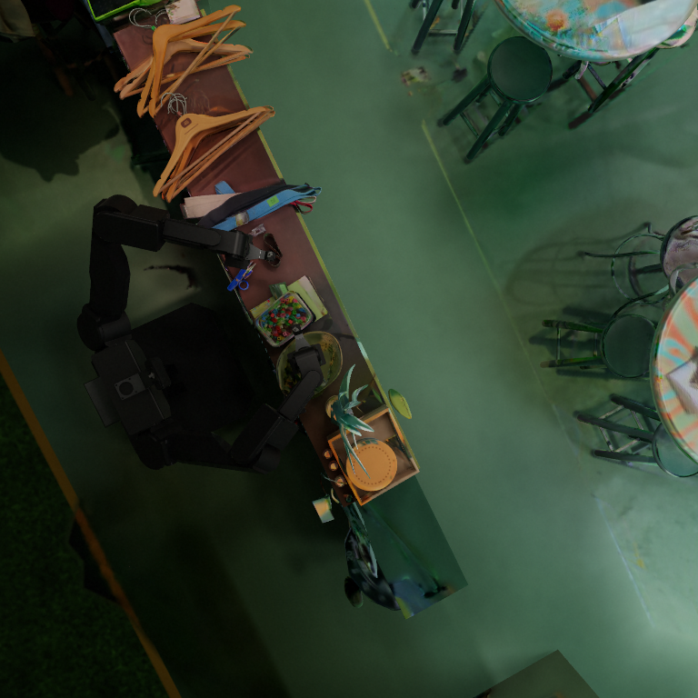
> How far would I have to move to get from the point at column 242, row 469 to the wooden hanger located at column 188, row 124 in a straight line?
About 3.6 ft.
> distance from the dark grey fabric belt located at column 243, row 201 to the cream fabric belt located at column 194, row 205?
About 0.5 ft.
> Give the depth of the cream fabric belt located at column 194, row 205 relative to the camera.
About 5.7 ft.
